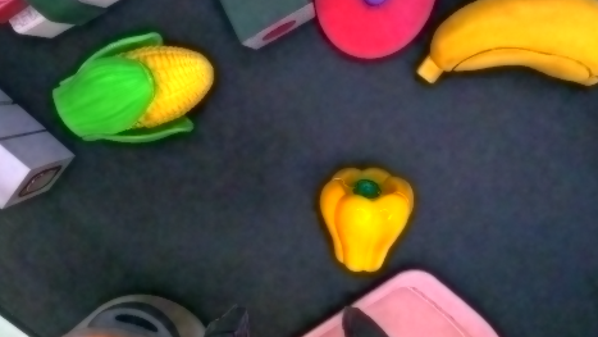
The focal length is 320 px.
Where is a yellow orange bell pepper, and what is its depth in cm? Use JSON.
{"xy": [351, 228], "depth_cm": 16.8}
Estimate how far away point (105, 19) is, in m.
0.18
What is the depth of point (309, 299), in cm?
24.4
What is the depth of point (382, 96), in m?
0.18
